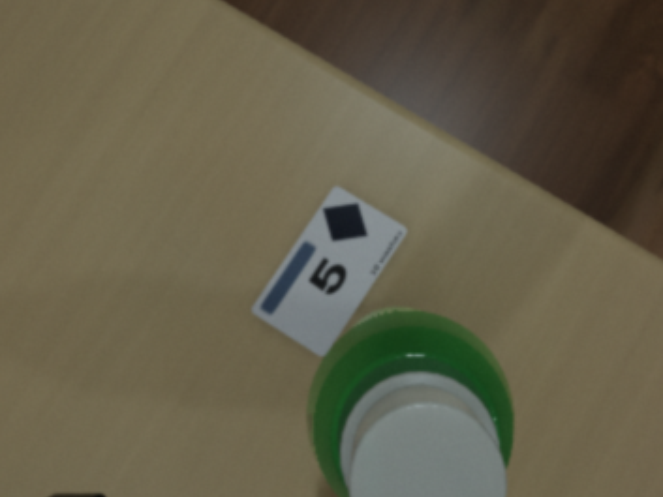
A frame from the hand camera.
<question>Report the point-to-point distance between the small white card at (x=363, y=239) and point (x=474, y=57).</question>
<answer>21.8 inches</answer>
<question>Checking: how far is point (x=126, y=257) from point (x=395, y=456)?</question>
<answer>10.4 inches</answer>
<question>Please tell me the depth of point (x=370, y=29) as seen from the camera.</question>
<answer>31.5 inches</answer>
